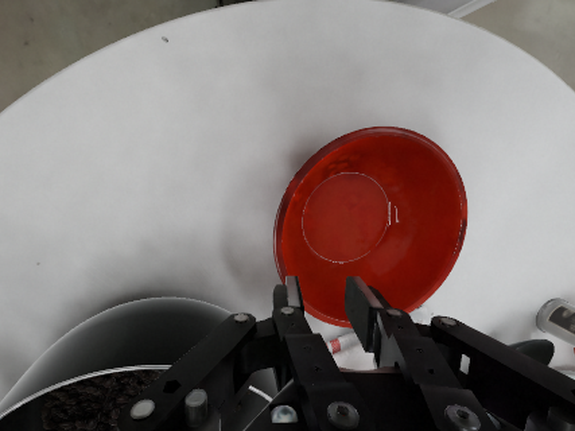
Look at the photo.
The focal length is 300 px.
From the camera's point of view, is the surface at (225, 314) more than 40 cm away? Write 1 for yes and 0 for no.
0
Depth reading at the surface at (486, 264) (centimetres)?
35.2
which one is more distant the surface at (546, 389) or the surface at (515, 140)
surface at (515, 140)
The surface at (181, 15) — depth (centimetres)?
83.6
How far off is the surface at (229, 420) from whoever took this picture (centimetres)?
31.5
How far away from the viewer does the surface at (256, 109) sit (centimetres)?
25.1
